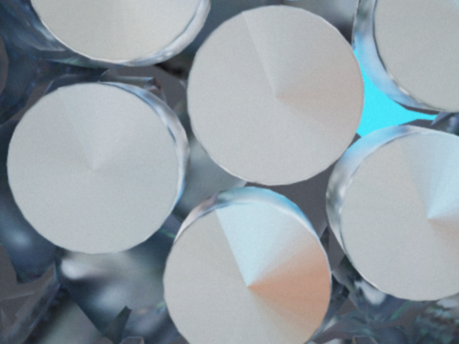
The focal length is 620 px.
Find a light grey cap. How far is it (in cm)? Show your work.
Pixel: (279, 126)
Edge pixels: (275, 5), (275, 184)
Apparent span = 184 − 5 = 179 px
Physical span ≈ 2.7 cm
Distance from the camera = focal length × physical span ÷ apparent span = 620 × 2.7 ÷ 179 = 9.4 cm
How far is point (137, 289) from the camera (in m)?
0.121
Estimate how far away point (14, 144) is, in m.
0.098
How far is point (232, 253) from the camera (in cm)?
10.1
